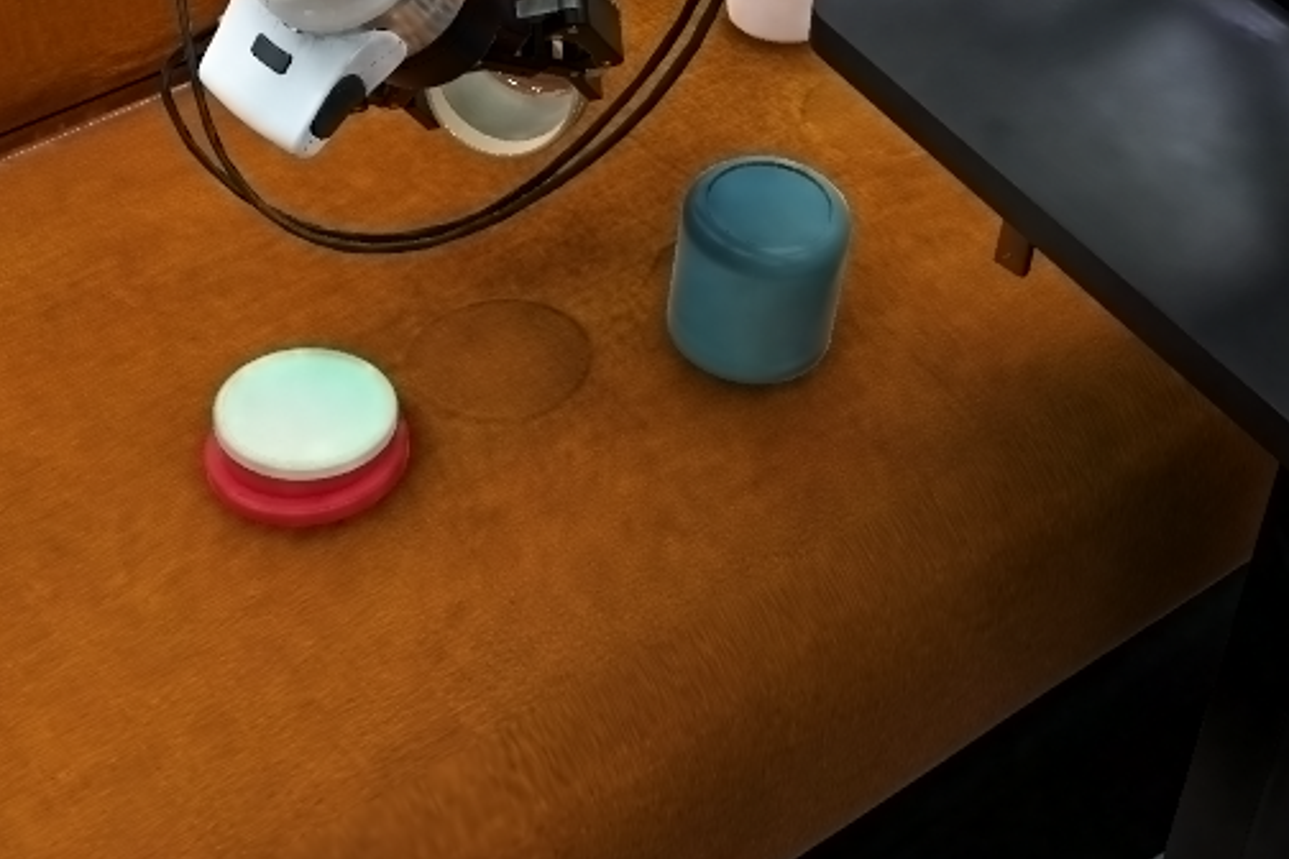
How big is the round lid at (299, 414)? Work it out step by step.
Real size ≈ 8.5 cm
Edges: (212, 414), (398, 414)
Size in pixels = 398 − 212 = 186 px
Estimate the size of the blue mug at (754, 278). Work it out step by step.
Real size ≈ 11.1 cm
Edges: (734, 380), (778, 159)
Size in pixels = √((778 − 734)² + (380 − 159)²) = 225 px
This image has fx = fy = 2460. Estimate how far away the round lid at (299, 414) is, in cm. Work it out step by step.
Distance = focal length × real size / size in pixels = 2460 × 8.5 / 186 = 112.4 cm
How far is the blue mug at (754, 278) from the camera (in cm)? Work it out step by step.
Distance = focal length × real size / size in pixels = 2460 × 11.1 / 225 = 121.4 cm
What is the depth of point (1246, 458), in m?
1.293
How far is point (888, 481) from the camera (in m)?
1.181
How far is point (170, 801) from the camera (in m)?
1.022
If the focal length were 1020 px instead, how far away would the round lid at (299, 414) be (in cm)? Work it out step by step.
Distance = focal length × real size / size in pixels = 1020 × 8.5 / 186 = 46.6 cm
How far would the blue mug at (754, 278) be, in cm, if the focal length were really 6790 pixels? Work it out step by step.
Distance = focal length × real size / size in pixels = 6790 × 11.1 / 225 = 335.0 cm
